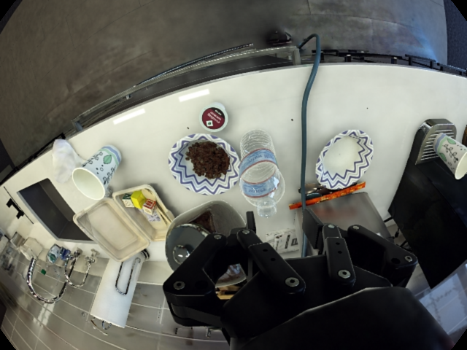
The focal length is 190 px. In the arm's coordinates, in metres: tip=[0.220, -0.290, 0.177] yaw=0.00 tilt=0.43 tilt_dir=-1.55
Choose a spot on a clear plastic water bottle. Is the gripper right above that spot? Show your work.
Clear plastic water bottle: pixel (260, 174)
Spot straight below the gripper: (256, 121)
Error right in the image ≈ -0.007 m (measured parallel to the ground, though from here the point appears right of the landing spot)
Error up in the image ≈ -0.014 m
Image right, in the arm's axes = (cos(yaw), sin(yaw)) = (cos(0.00), sin(0.00)) = (1.000, 0.000)
Image up, in the arm's axes = (-sin(yaw), cos(yaw)) = (0.000, 1.000)
Move = error right × image right + error up × image up = -0.007 × (1.000, 0.000) + (-0.014) × (0.000, 1.000) = (-0.007, -0.014) m
Target = tip + move = (0.220, -0.290) + (-0.007, -0.014) = (0.213, -0.304) m
Distance to move = √((-0.007)² + (-0.014)²) = 0.016 m
Lined up (within 0.02 m)? 0.016 < 0.02, so yes
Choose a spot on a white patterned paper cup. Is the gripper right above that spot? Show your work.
White patterned paper cup: pixel (92, 176)
Spot straight below the gripper: (256, 121)
Error right in the image ≈ -0.379 m
Error up in the image ≈ -0.080 m
Image right, in the arm's axes = (cos(yaw), sin(yaw)) = (cos(0.00), sin(0.00)) = (1.000, 0.000)
Image up, in the arm's axes = (-sin(yaw), cos(yaw)) = (0.000, 1.000)
Move = error right × image right + error up × image up = -0.379 × (1.000, 0.000) + (-0.080) × (0.000, 1.000) = (-0.379, -0.080) m
Target = tip + move = (0.220, -0.290) + (-0.379, -0.080) = (-0.159, -0.370) m
Distance to move = √((-0.379)² + (-0.080)²) = 0.387 m
Lined up (within 0.02 m)? 0.387 ≥ 0.02, so no
